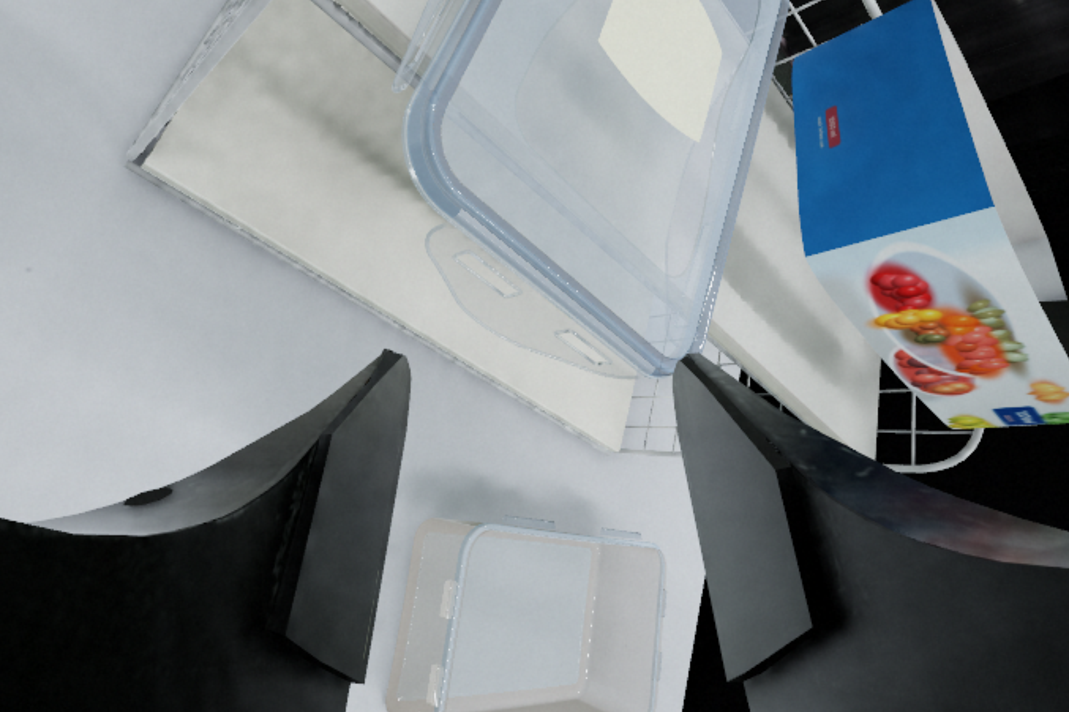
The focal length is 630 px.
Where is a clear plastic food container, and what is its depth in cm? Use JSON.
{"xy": [485, 690], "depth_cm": 40.8}
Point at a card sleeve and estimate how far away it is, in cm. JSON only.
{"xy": [963, 324], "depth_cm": 21.6}
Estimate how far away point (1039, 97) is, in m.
1.162
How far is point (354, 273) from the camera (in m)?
0.360
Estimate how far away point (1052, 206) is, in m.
1.372
